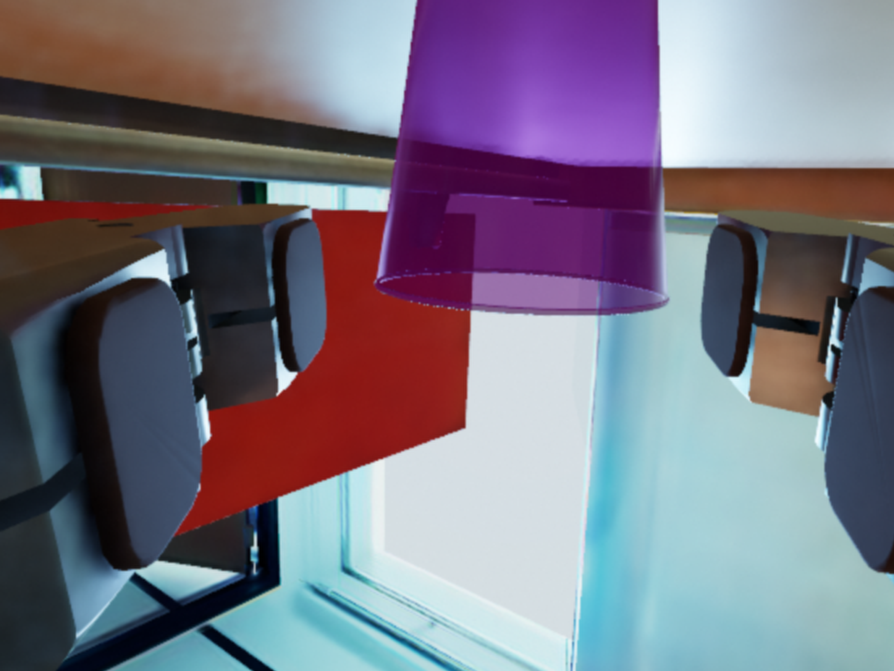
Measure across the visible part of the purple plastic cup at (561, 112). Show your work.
True size ≈ 6.0 cm
Opposite edges: (402, 108), (660, 116)
Size in pixels = √((660 - 402)² + (116 - 108)²) = 258 px
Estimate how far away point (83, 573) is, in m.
0.057
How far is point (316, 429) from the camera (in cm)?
68.7
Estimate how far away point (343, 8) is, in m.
0.207
